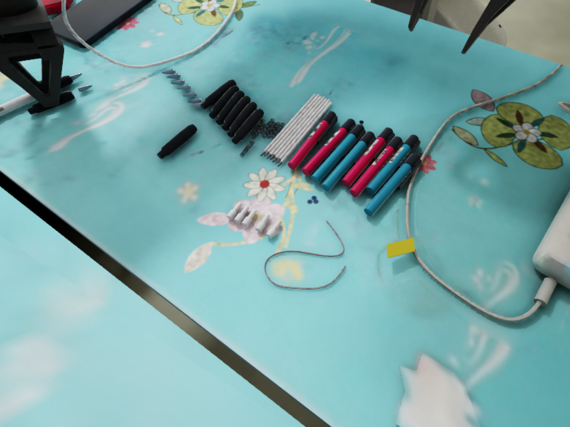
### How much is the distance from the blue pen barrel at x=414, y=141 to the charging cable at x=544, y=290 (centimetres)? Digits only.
17.7

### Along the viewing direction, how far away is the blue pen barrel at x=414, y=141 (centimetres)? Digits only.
37.8

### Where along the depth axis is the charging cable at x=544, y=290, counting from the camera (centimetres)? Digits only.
28.9

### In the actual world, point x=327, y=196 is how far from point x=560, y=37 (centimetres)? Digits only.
176.2

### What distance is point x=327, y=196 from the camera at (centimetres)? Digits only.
36.5

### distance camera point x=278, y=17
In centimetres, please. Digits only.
52.9

